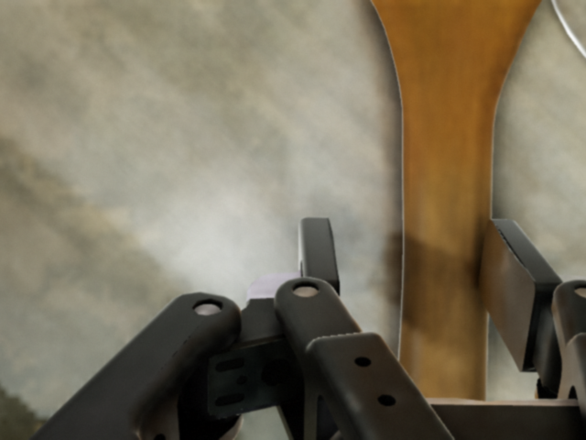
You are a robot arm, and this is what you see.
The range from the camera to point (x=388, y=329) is 191 millimetres.
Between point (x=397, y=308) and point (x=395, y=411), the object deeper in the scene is point (x=397, y=308).
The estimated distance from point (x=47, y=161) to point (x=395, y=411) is 134 millimetres.
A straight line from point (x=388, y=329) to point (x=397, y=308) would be 7 millimetres long.
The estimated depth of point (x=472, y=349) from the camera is 180 millimetres.
